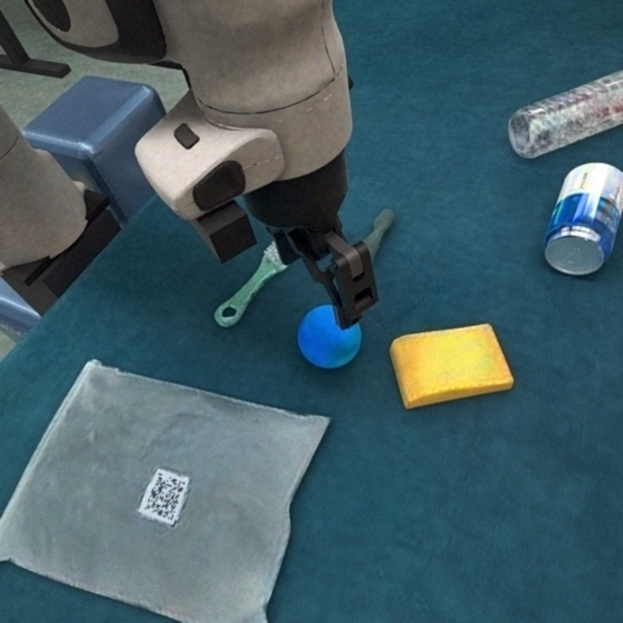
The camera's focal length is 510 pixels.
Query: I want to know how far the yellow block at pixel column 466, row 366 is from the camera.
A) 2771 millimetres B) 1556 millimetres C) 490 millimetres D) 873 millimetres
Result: C
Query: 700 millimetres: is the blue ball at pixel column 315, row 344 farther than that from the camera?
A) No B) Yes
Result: A
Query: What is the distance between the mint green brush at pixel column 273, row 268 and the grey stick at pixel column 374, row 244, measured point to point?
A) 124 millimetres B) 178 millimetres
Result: A
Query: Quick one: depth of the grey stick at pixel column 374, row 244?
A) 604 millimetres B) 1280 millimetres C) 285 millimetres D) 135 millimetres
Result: A
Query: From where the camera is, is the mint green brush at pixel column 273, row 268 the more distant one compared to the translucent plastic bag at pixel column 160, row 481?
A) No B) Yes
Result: B
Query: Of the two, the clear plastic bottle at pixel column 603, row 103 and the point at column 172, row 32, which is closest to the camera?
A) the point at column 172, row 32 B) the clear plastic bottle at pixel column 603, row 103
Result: A
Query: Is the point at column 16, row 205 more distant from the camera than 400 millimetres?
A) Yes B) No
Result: A
